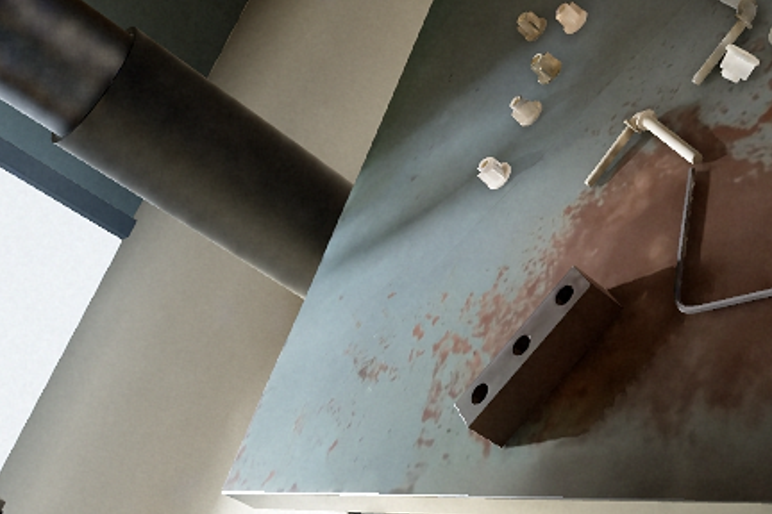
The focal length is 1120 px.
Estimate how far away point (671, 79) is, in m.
0.796
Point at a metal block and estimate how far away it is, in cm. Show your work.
Location: (528, 382)
Opposite edges: (472, 431), (600, 284)
Span in pixels = sqrt((600 - 472)^2 + (431 - 284)^2) = 195 px
Actual span: about 12.1 cm
Depth = focal length * actual span / span in pixels = 1120 * 12.1 / 195 = 69.5 cm
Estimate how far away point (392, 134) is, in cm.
108.0
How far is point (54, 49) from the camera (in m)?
1.166
